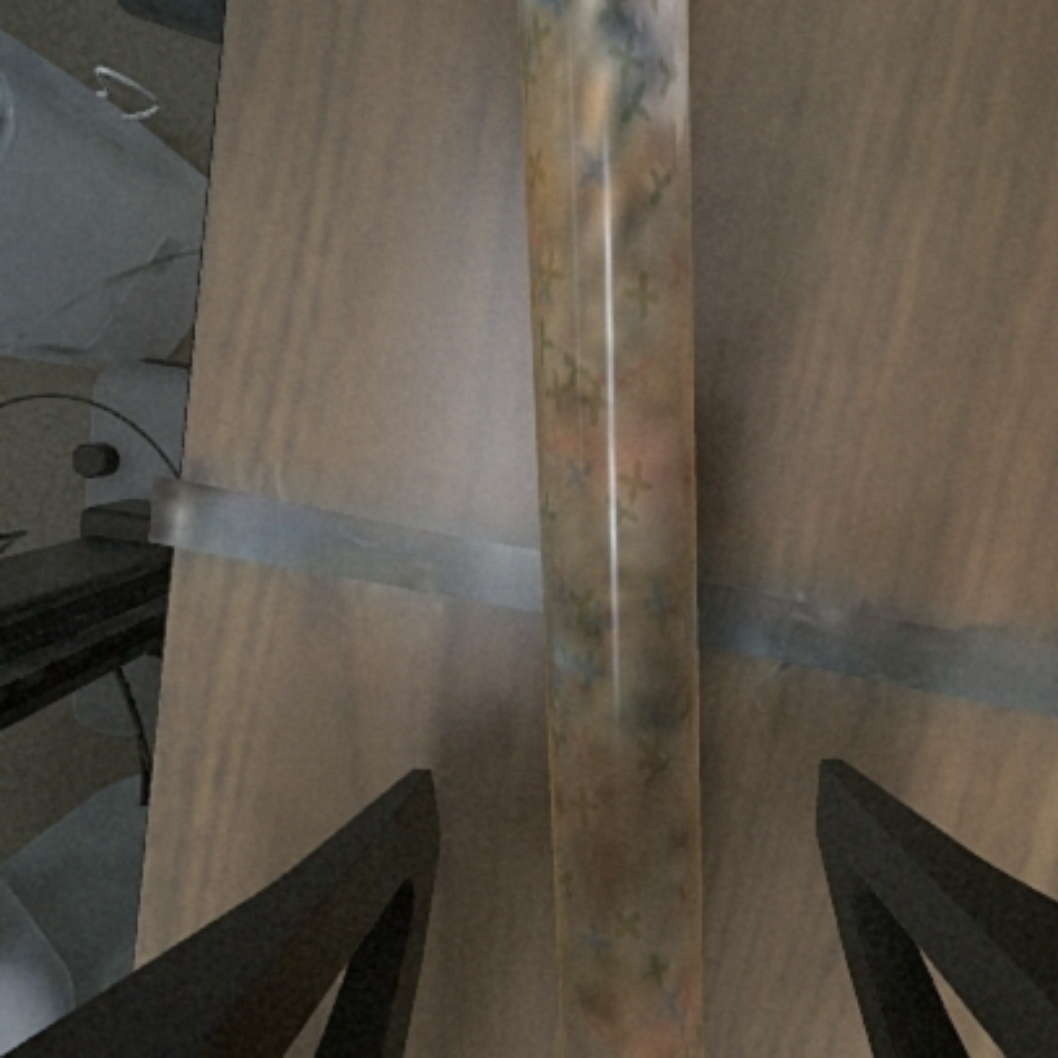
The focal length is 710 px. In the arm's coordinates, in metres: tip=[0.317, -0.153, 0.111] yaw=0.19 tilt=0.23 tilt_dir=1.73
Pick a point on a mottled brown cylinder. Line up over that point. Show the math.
Mottled brown cylinder: at (606, 196)
Where the gripper would land: (621, 717)
Offset right in the picture ≈ 0.000 m
Offset up in the picture ≈ 0.097 m
Picture right, in the arm's axes = (cos(yaw), sin(yaw)) = (cos(0.19), sin(0.19)) = (0.982, 0.189)
Picture up, in the arm's axes = (-sin(yaw), cos(yaw)) = (-0.189, 0.982)
Move = offset right × picture right + offset up × picture up = 0.000 × (0.982, 0.189) + 0.097 × (-0.189, 0.982) = (-0.018, 0.095) m
New position = tip + move = (0.317, -0.153) + (-0.018, 0.095) = (0.299, -0.058) m
Length of the move = √((-0.018)² + 0.095²) = 0.097 m
Lined up already (within 0.02 m)? 0.097 ≥ 0.02, so no
